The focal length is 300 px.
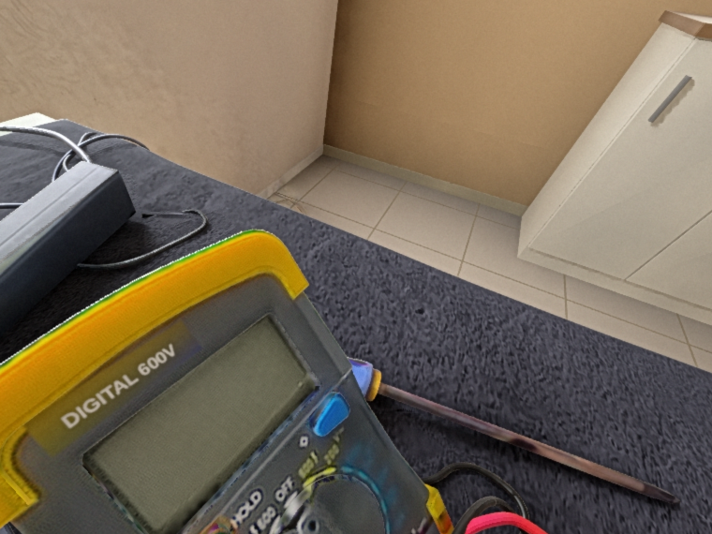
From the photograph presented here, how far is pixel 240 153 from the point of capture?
1.315 m

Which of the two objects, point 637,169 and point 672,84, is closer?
point 672,84

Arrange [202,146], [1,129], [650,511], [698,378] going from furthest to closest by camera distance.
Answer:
[202,146], [1,129], [698,378], [650,511]

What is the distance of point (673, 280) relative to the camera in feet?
4.845

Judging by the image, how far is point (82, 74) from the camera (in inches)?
26.07

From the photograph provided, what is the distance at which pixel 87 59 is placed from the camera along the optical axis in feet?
2.182

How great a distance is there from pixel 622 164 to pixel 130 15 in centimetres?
161.7

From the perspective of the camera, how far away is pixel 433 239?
5.392 ft

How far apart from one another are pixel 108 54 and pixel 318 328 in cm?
102.3

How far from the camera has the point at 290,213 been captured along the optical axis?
0.265 meters

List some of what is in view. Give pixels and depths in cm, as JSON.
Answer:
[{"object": "long power adapter", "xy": [80, 208], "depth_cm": 16.5}, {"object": "blue screwdriver", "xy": [363, 369], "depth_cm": 14.2}, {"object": "multimeter", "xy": [269, 509], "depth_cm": 6.1}]

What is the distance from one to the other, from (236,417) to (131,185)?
0.283 metres

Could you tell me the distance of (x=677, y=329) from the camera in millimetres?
1484

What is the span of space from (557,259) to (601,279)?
0.665ft

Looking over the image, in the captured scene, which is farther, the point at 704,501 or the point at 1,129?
the point at 1,129

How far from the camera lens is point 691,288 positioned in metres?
1.471

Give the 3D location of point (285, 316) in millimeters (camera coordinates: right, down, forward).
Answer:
(-21, 14, 77)

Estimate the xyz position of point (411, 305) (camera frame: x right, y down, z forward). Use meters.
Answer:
(0.032, 0.030, 0.212)
